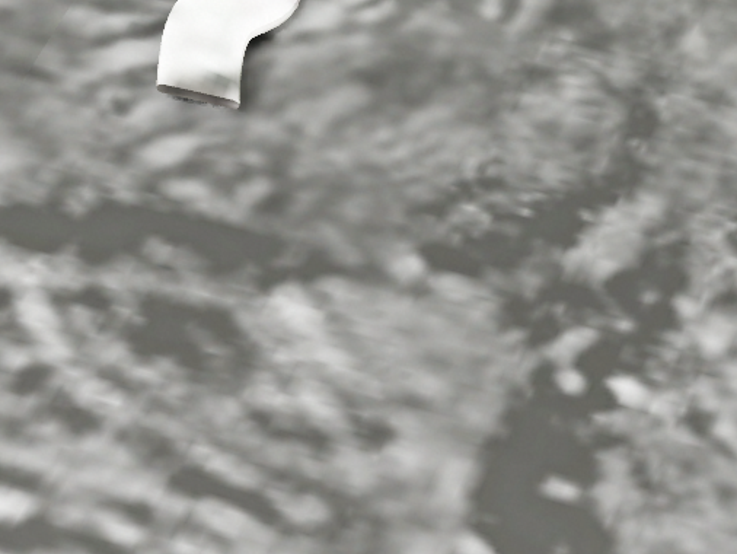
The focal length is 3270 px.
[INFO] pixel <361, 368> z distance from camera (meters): 0.55
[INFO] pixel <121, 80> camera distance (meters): 0.60
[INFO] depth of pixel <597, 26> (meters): 0.61
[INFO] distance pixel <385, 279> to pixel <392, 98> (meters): 0.05
